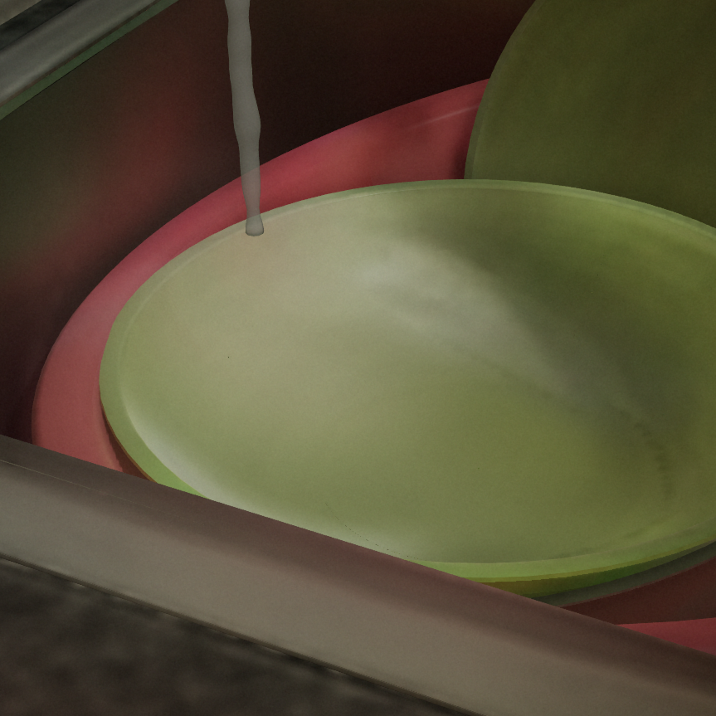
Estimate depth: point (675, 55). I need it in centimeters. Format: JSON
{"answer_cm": 62.1}

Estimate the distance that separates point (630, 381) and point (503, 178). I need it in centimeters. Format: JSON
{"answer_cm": 10.0}

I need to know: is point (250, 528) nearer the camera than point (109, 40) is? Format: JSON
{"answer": true}

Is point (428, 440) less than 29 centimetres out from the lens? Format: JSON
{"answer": false}

